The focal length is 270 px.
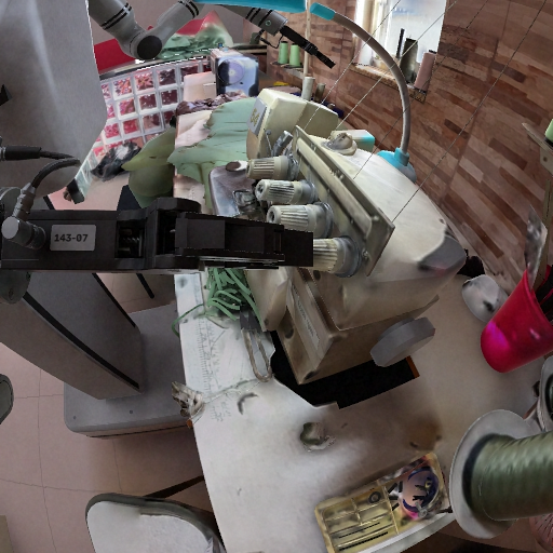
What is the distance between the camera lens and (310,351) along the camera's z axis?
0.263 m

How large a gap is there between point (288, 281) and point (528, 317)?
0.287 metres

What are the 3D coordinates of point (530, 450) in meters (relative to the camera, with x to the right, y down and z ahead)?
(0.185, 0.127, 0.106)

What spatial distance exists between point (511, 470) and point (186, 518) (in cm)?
33.7

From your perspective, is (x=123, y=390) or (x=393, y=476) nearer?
(x=393, y=476)

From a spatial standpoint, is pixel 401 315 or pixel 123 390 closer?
pixel 401 315

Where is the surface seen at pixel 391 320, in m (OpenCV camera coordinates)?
(0.097, 0.037, 0.215)

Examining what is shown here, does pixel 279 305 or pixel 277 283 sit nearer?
pixel 277 283

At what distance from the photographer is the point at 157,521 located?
21.3 cm

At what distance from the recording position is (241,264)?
6.26 inches

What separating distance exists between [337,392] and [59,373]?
1.912 ft

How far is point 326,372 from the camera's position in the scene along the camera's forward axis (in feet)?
0.940

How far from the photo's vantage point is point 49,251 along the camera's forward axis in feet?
0.270

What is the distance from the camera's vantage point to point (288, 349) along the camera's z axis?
0.304 metres

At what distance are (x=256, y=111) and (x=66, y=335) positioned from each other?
1.513ft

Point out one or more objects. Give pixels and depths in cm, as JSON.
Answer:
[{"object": "yellow compartment tray", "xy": [371, 511], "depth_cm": 20.1}, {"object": "cream thread stand", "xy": [506, 422], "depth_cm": 16.1}, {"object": "cream overlock sewing machine", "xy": [373, 305], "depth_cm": 17.6}]

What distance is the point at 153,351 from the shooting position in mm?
767

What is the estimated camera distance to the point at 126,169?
79.5 centimetres
